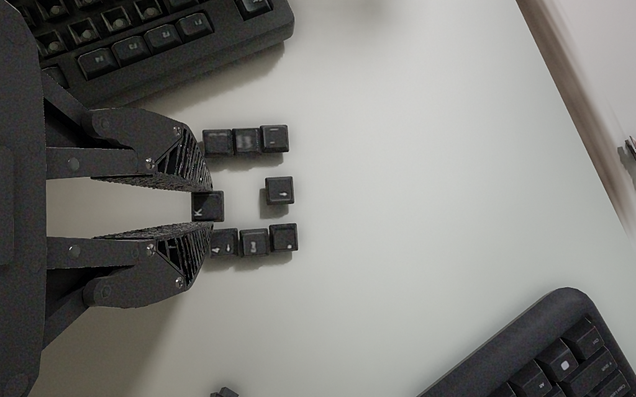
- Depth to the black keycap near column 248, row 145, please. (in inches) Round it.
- roughly 9 in
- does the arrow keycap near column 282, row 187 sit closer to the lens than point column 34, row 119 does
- no
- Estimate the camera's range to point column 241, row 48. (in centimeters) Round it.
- roughly 21 cm
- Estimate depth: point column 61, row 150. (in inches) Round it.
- roughly 4 in
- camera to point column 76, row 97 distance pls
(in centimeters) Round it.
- roughly 19 cm
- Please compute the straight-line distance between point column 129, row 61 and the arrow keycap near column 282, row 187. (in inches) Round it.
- roughly 4 in
